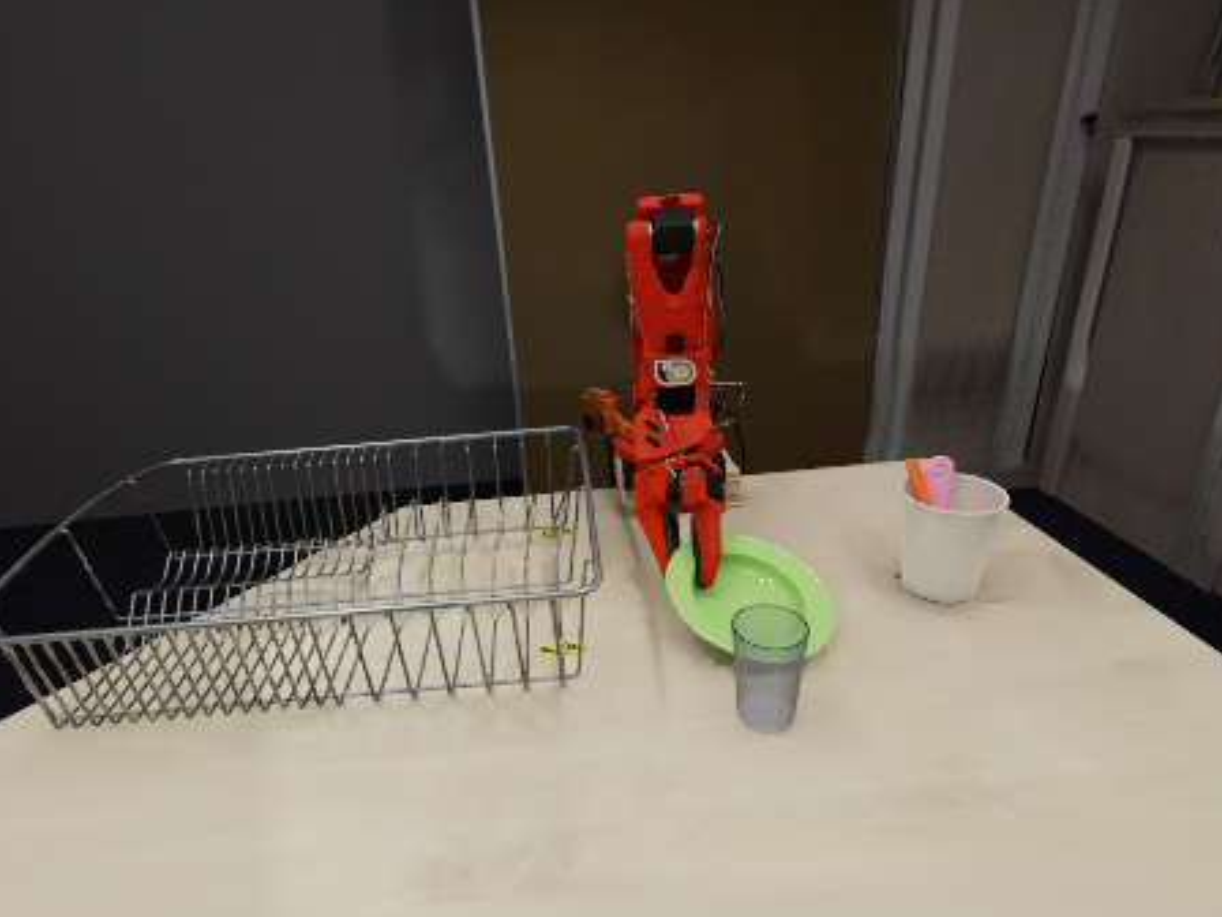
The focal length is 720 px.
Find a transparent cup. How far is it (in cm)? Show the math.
Pixel: (776, 686)
Edge pixels: (770, 605), (770, 734)
Apparent span = 734 − 605 = 129 px
Physical span ≈ 7.8 cm
Distance = focal length × physical span ÷ apparent span = 720 × 7.8 ÷ 129 = 43.5 cm
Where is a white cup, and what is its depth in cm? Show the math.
Pixel: (947, 558)
Edge pixels: (948, 602), (955, 472)
Apparent span = √((955 − 948)² + (602 − 472)²) = 130 px
Physical span ≈ 10.3 cm
Distance = focal length × physical span ÷ apparent span = 720 × 10.3 ÷ 130 = 57.0 cm
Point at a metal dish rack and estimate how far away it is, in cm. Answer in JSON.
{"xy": [410, 607], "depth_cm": 43.7}
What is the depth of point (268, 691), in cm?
52.1
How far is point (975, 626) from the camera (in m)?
0.526
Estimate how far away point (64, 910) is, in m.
0.374
